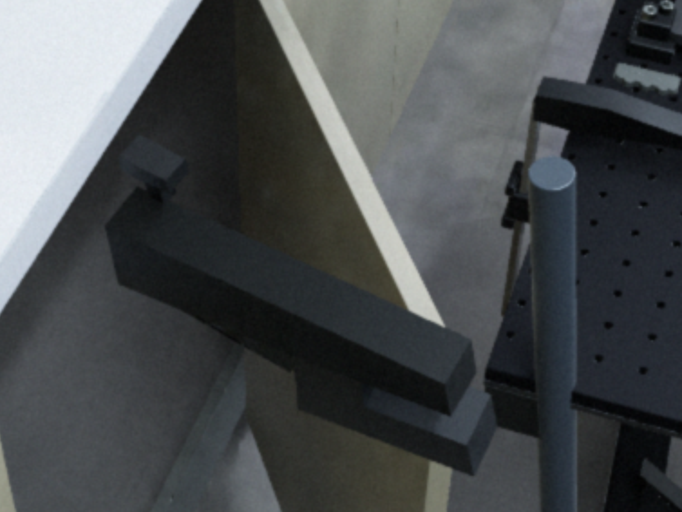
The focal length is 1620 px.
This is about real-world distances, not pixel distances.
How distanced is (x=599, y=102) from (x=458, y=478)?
2.766 ft

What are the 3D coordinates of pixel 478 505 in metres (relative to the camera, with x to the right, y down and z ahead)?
(0.159, 0.288, 1.868)

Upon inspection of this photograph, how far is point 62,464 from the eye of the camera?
6.215ft

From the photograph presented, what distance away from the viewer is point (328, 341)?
2.437 feet

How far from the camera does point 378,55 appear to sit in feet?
6.326

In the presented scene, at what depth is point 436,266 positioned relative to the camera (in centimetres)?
211.5

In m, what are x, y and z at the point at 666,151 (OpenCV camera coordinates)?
(0.237, -0.076, 1.169)

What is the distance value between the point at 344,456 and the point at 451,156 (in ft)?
3.124

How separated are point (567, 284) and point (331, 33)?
795 millimetres

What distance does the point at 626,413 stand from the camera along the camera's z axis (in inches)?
40.04

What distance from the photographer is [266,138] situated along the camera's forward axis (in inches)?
54.17

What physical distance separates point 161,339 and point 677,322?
1062 mm

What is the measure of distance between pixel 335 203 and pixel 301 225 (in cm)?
13.2

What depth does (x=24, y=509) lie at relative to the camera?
6.076 ft

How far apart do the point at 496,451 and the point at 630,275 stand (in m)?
0.861

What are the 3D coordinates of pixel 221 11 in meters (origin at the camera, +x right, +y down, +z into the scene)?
(-0.181, -0.371, 2.453)

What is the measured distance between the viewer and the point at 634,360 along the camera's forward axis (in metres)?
1.037

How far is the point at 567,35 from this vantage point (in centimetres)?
243.9
